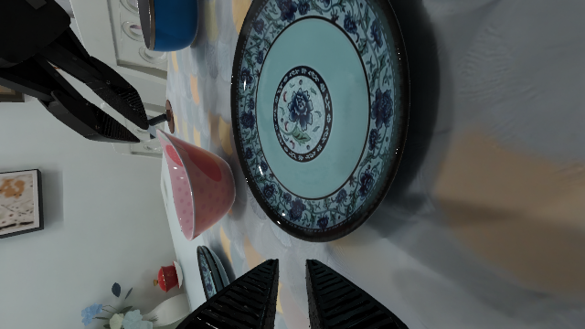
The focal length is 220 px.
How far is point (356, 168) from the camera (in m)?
0.13
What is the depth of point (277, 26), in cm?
16.7
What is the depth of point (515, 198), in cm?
8.3
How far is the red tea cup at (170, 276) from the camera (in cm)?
90.1
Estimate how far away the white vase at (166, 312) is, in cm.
85.0
